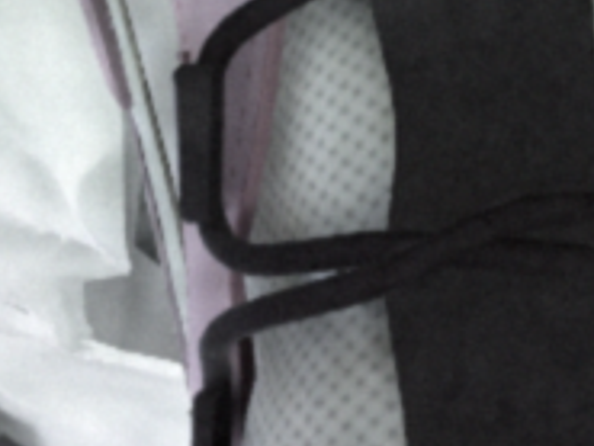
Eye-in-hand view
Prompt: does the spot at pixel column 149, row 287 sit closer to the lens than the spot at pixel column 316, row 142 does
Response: No.

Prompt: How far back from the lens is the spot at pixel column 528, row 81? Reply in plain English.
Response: Along the camera's viewing axis, the spot at pixel column 528, row 81 is 10.1 cm out.

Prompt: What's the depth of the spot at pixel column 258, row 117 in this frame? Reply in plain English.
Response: The z-distance from the camera to the spot at pixel column 258, row 117 is 11.9 cm.

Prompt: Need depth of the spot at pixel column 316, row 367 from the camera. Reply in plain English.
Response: The camera is separated from the spot at pixel column 316, row 367 by 10.8 cm.

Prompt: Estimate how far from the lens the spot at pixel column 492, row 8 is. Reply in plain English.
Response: The spot at pixel column 492, row 8 appears at a camera distance of 10.2 cm.

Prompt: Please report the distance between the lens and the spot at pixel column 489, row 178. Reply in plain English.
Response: The picture puts the spot at pixel column 489, row 178 at a depth of 10.0 cm.

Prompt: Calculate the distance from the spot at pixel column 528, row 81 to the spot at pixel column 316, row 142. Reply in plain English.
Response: The segment joining the spot at pixel column 528, row 81 and the spot at pixel column 316, row 142 has a length of 1.8 cm.

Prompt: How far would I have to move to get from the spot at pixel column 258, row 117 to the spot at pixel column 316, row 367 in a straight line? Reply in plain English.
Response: Measured in 3D, the distance from the spot at pixel column 258, row 117 to the spot at pixel column 316, row 367 is 2.2 cm.

